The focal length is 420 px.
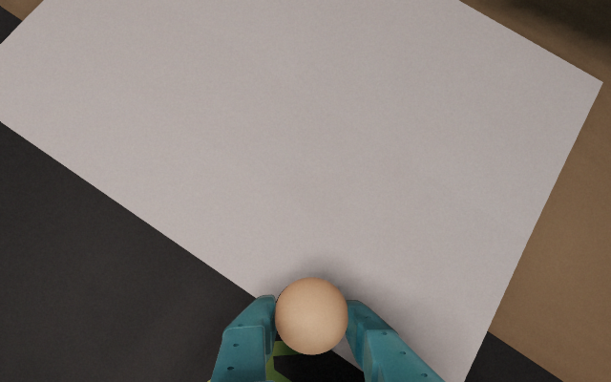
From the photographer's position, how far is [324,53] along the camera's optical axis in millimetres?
240

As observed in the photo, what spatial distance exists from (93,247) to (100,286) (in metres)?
0.019

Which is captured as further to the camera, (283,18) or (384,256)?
(283,18)

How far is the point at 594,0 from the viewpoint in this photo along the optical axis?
0.851ft

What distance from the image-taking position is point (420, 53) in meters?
0.243

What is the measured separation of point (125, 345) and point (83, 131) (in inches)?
4.36

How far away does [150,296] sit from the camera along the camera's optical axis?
0.661ft

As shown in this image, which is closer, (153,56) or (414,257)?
(414,257)

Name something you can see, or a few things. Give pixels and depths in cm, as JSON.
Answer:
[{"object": "light orange ball", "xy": [308, 330], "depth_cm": 13.1}]

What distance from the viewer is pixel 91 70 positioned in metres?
0.228

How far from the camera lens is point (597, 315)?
8.32 inches

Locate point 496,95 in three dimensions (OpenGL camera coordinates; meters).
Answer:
(0.109, 0.055, -0.238)

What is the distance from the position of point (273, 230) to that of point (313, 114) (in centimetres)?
6.8

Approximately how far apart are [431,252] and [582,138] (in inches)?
4.42

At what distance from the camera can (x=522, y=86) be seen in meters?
0.240

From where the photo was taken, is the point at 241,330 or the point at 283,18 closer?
the point at 241,330

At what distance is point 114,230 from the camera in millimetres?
209

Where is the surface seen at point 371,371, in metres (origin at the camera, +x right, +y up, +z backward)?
(0.018, -0.049, -0.114)
